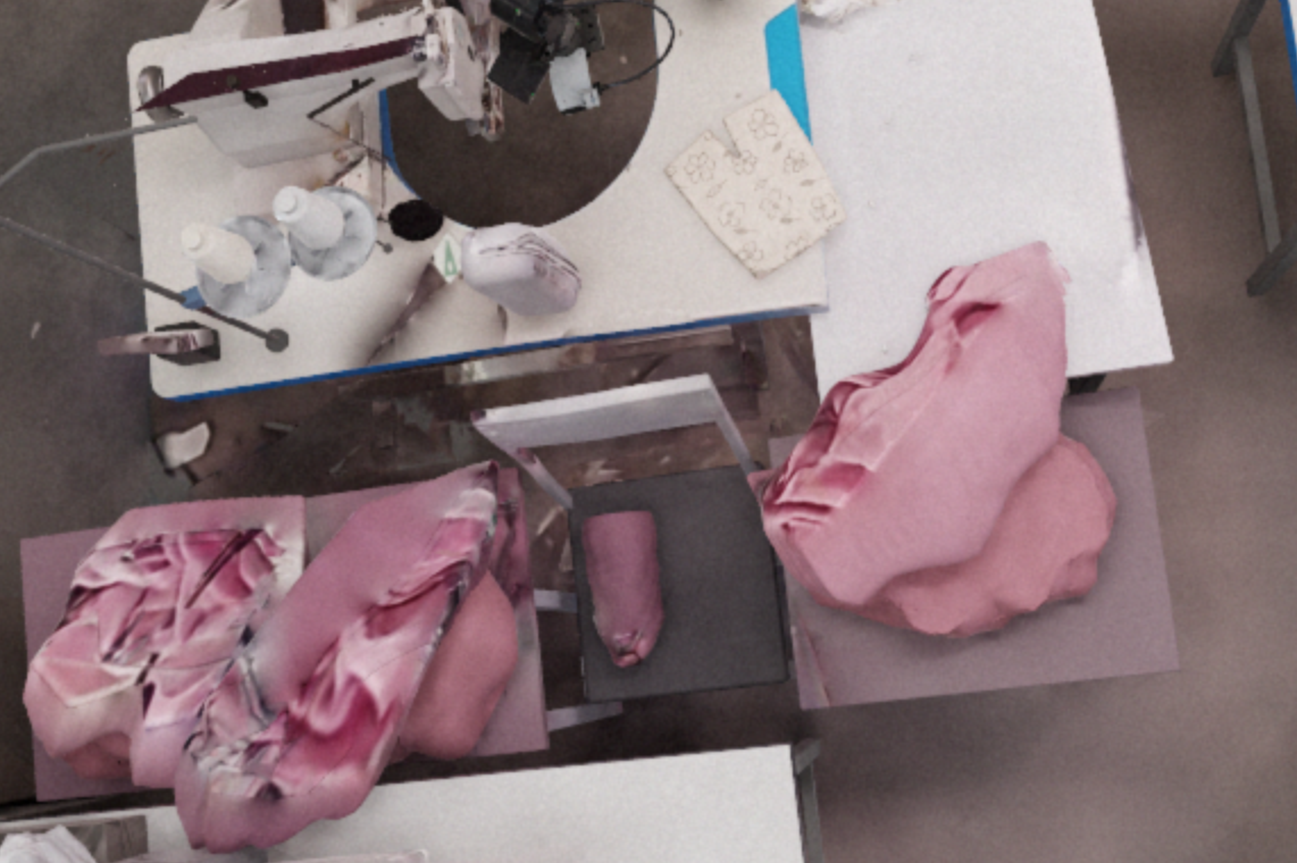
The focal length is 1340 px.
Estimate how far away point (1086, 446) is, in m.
2.019
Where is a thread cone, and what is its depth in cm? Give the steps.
Location: (221, 264)
Opposite edges: (181, 234), (254, 270)
Size in the image = √((254 - 181)² + (270 - 234)²) = 81 px
True size ≈ 11.3 cm
Distance = focal length × true size / size in the image = 1340 × 11.3 / 81 = 186.9 cm
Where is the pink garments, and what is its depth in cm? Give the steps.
Location: (337, 743)
Opposite edges: (287, 839), (382, 552)
Size in the image = √((382 - 287)² + (839 - 552)²) = 302 px
True size ≈ 44.9 cm
Distance = focal length × true size / size in the image = 1340 × 44.9 / 302 = 199.2 cm
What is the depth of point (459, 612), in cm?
206.0
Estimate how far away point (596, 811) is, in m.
1.980
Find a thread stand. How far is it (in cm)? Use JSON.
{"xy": [273, 257], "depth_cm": 184.2}
